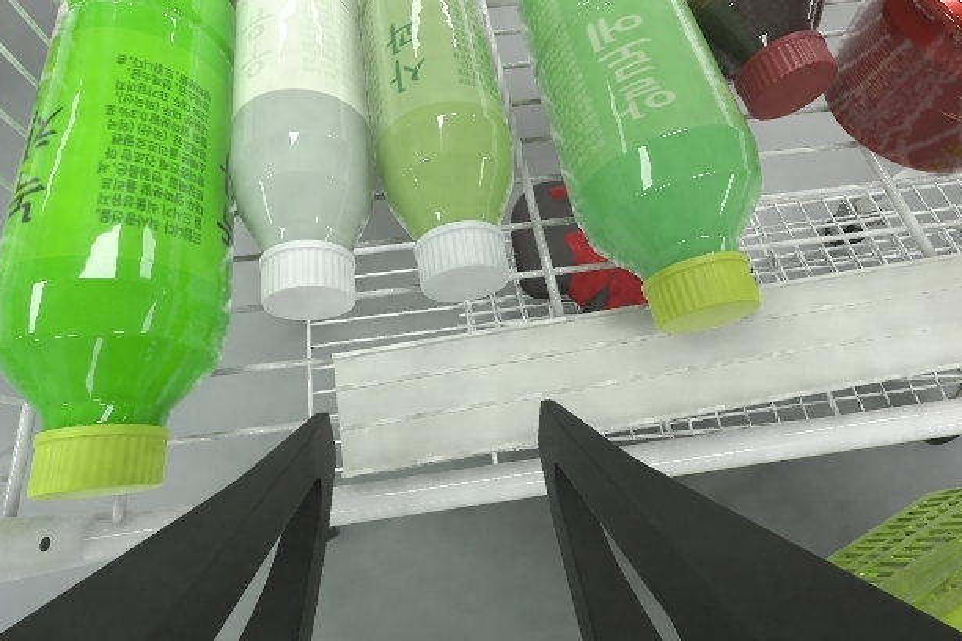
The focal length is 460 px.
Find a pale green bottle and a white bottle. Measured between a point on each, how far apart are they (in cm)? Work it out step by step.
Pale green bottle: at (412, 104), depth ≈ 15.8 cm
White bottle: at (285, 55), depth ≈ 16.4 cm
Gap across the image ≈ 4.9 cm
Depth gap = 16.4 - 15.8 = 0.6 cm
Straight-line distance = √(gap across the image² + depth gap²) = √(4.9² + 0.6²) = 4.9 cm
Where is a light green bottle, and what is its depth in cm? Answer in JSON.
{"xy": [656, 179], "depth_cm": 14.2}
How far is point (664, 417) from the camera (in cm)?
15.8
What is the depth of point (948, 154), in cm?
19.3
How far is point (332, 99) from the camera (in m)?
0.163
